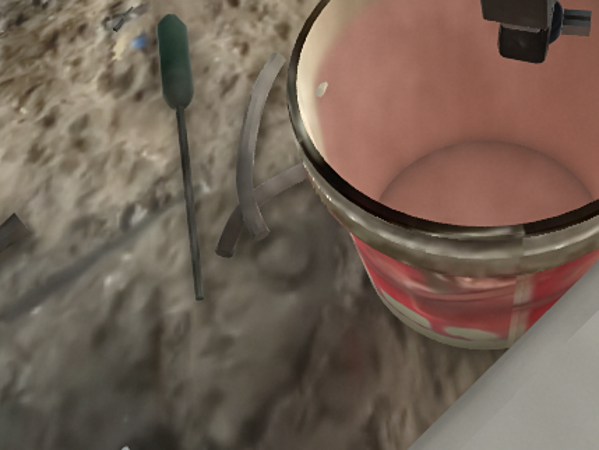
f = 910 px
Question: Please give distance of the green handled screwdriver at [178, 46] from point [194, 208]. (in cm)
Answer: 15.2cm.

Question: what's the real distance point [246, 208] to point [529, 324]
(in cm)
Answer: 22.5cm.

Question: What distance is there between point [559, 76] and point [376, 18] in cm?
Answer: 13.2cm.

